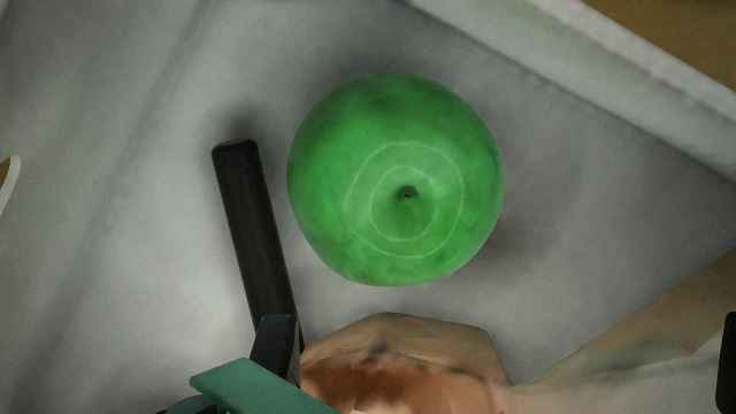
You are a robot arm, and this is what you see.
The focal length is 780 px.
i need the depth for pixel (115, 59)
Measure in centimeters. 24.1 cm
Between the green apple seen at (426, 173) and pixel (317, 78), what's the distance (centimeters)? 8.5 cm
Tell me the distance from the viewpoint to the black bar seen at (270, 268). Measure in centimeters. 31.1 cm
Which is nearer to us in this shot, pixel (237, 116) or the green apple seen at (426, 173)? the green apple seen at (426, 173)
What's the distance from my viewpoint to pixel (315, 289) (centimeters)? 33.7 cm
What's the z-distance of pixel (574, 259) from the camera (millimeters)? 337 mm
